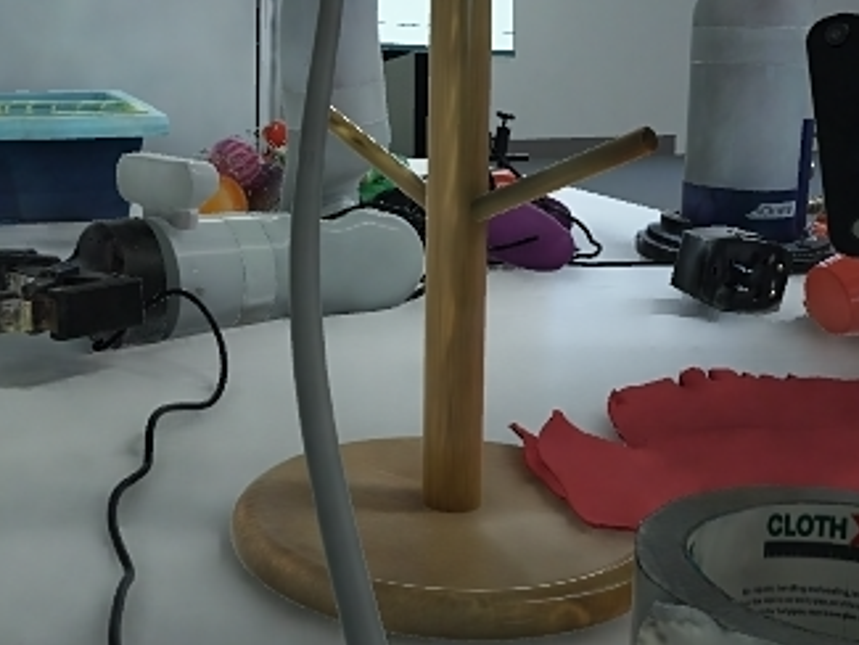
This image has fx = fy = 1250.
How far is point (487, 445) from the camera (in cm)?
54.3
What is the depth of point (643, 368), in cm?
71.2
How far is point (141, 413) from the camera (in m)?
0.627
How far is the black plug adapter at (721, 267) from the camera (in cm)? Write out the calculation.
Real size ≈ 7.4 cm
Endpoints: (676, 255), (786, 285)
Apparent size = √((786 − 676)² + (285 − 255)²) = 114 px
Distance = focal length × real size ÷ apparent size = 1250 × 7.4 ÷ 114 = 81.1 cm
